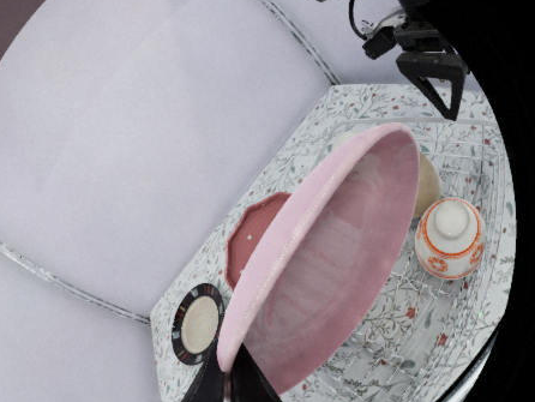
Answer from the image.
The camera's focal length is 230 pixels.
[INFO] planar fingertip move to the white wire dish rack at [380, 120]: 246 millimetres to the right; 129 millimetres up
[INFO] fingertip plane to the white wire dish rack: 259 millimetres
